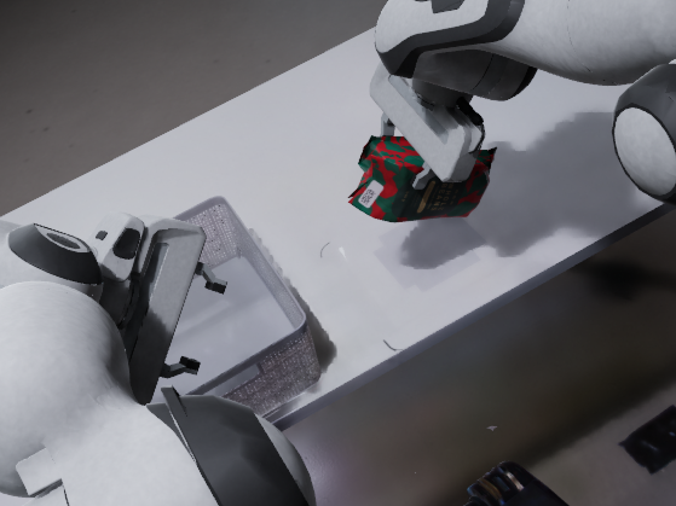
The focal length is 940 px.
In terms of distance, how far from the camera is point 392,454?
2.09 meters

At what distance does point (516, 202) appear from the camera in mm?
1459

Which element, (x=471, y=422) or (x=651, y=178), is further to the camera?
(x=471, y=422)

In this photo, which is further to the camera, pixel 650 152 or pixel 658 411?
pixel 658 411

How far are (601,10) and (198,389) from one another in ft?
2.26

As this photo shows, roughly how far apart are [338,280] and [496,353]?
886 millimetres

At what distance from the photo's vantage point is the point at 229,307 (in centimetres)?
144.9

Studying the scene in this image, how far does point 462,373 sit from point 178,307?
1.32 m

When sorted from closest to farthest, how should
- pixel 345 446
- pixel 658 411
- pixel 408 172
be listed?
pixel 408 172
pixel 658 411
pixel 345 446

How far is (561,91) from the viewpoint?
1.62 metres

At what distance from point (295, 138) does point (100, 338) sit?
3.998ft

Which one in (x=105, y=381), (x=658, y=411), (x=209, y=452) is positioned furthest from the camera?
(x=658, y=411)

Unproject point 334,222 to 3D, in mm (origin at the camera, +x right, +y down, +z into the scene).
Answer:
(-6, -49, 1531)

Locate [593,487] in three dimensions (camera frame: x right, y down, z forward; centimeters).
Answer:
(51.8, 47.7, 192.1)

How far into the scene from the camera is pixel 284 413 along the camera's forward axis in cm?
128.3

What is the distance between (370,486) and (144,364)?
1.18 m

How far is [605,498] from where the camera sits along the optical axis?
189.8 centimetres

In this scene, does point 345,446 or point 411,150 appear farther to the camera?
point 345,446

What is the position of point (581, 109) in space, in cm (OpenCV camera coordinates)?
(40.3, -23.9, 157.5)

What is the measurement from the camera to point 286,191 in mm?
1620

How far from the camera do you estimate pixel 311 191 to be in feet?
5.26

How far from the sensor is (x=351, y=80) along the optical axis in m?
1.81

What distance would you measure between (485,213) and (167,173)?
24.53 inches
